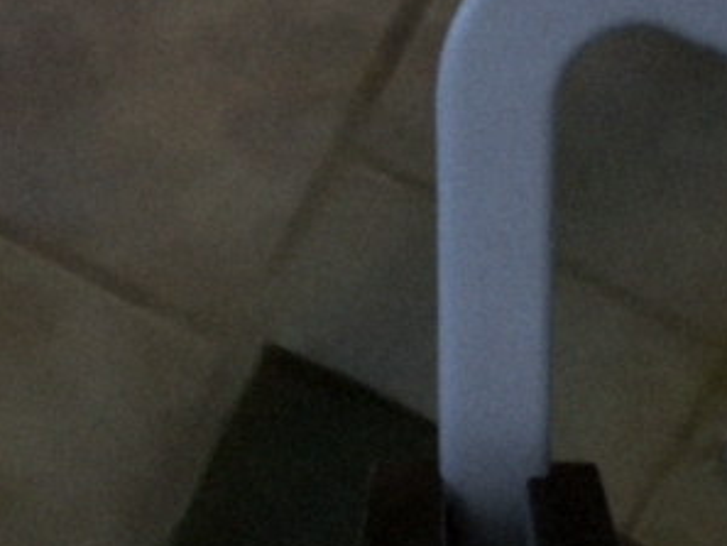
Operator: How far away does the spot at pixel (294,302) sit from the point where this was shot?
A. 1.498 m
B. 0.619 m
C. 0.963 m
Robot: C
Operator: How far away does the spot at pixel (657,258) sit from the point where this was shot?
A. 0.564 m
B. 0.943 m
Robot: B
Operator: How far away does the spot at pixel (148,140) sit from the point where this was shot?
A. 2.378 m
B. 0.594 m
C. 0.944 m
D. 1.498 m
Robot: C
